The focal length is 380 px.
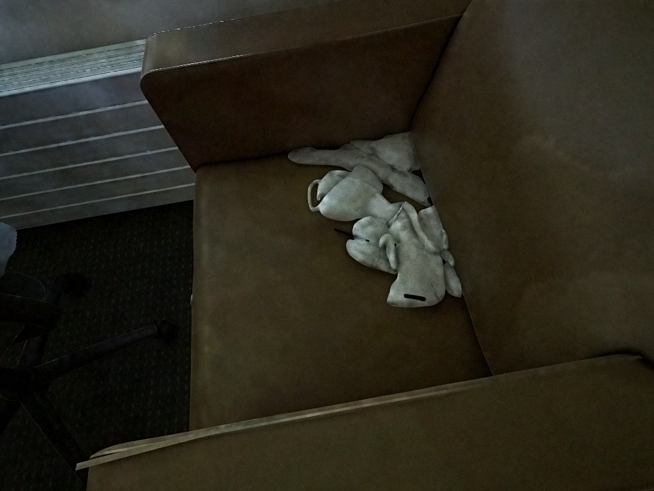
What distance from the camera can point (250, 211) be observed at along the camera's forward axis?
2.514ft

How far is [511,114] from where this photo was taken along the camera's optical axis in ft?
1.667

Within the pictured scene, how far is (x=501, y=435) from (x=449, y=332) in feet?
1.011

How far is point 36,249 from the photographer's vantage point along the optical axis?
1334mm

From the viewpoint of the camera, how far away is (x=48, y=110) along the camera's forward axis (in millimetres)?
838

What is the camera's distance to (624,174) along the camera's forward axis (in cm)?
36.9

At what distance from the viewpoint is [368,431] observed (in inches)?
14.47

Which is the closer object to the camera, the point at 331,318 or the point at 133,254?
the point at 331,318

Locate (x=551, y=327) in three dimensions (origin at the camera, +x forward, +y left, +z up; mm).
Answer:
(466, -274, -99)

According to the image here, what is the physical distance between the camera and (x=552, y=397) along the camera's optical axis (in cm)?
36.3

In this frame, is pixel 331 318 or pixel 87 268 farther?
pixel 87 268

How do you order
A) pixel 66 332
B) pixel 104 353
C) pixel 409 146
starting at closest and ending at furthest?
pixel 409 146 → pixel 104 353 → pixel 66 332

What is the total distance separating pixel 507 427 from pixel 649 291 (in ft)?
0.602

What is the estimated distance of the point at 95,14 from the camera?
80.2cm

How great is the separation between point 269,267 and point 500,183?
407 mm

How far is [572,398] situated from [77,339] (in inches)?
50.56

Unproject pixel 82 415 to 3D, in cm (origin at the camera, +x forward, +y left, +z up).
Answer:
(106.0, 67.9, -47.0)
